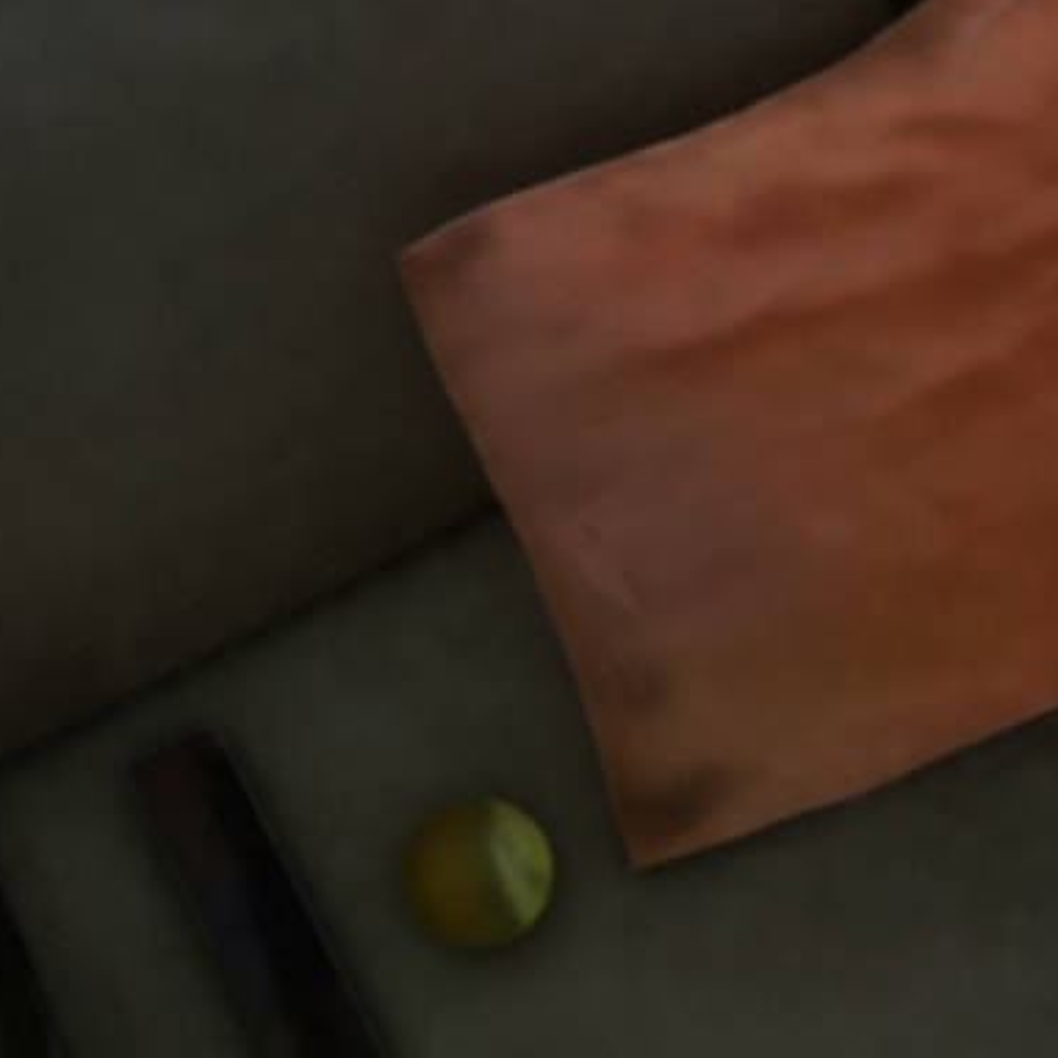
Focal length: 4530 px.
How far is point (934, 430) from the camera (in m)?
1.875
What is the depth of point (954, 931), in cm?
200.2
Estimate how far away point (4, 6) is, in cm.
174.8
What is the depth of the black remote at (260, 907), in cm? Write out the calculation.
Actual size ≈ 4.4 cm
Endpoints: (207, 934), (298, 889)
Size in pixels = √((298 − 207)² + (934 − 889)²) = 102 px
Depth = focal length × actual size ÷ size in pixels = 4530 × 4.4 ÷ 102 = 195.4 cm
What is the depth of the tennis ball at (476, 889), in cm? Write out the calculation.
Actual size ≈ 6.4 cm
Endpoints: (476, 797), (476, 946)
Size in pixels = 946 − 797 = 149 px
Depth = focal length × actual size ÷ size in pixels = 4530 × 6.4 ÷ 149 = 194.6 cm
